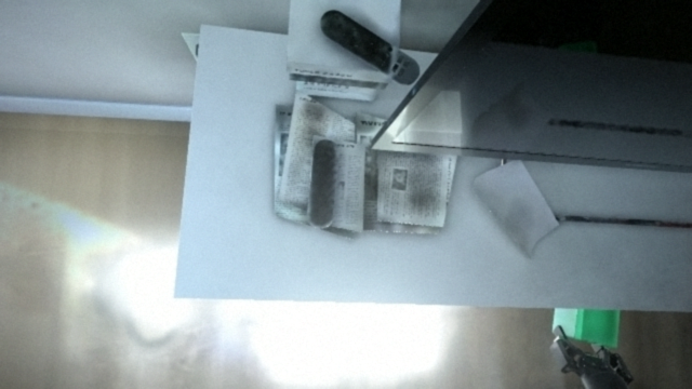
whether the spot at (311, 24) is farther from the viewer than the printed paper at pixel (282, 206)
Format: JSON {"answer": false}
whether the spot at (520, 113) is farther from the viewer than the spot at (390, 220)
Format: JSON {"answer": false}
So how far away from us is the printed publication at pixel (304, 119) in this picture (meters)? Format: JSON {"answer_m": 0.610}
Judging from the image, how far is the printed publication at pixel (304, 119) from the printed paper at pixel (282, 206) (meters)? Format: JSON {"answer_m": 0.147}
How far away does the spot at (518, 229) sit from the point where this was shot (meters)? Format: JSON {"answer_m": 0.660}
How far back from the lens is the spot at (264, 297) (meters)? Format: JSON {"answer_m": 0.596}
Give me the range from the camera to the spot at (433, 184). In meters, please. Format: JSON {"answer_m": 0.632}
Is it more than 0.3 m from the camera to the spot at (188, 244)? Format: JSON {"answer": true}
